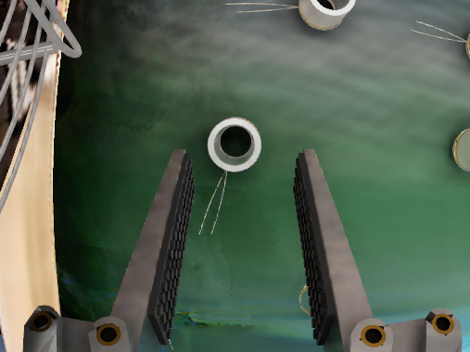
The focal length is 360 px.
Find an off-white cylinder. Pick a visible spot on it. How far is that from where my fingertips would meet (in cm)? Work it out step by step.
Where the fingertips would meet: pixel (243, 171), depth ≈ 14.7 cm
Off-white cylinder: pixel (253, 153), depth ≈ 16.4 cm
Forward = object depth − fingertip depth = 16.4 − 14.7 = 1.7 cm
Right of the fingertips ≈ 0.4 cm
Down from the fingertips ≈ -0.7 cm
Total distance = √(forward² + right² + down²) = √(1.7² + 0.4² + (-0.7)²) = 1.9 cm
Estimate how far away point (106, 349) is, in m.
0.064
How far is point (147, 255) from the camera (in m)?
0.095
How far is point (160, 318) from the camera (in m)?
0.084
